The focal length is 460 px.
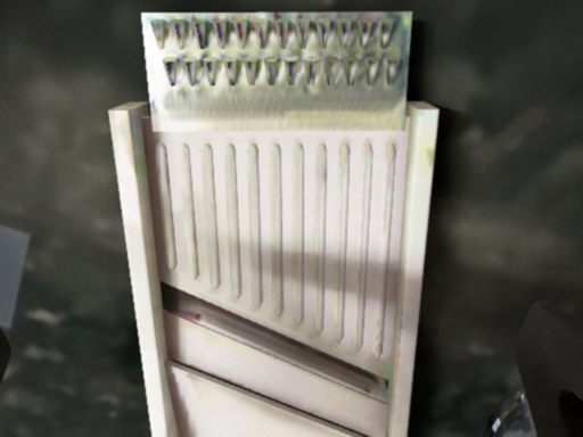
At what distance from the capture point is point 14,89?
130 mm

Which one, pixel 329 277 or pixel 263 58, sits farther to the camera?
pixel 329 277

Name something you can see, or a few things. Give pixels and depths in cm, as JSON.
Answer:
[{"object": "white mandoline slicer", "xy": [256, 280], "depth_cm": 14.1}]

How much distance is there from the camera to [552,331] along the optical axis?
3.04 inches

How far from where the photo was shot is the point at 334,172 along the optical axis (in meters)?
0.129

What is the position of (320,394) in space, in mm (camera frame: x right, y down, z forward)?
(10, 61, 159)

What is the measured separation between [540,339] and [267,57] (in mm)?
88

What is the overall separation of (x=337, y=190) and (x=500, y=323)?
7.9 centimetres

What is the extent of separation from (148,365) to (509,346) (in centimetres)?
12.4

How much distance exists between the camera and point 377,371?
0.507 feet

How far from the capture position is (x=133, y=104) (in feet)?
0.417

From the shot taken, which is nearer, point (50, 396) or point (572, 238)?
point (572, 238)

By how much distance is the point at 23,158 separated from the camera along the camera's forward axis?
138 millimetres

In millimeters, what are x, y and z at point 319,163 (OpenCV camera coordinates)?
(8, -15, 128)

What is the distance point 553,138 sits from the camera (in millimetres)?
135

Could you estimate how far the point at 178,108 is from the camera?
122 mm

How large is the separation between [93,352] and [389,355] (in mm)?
105
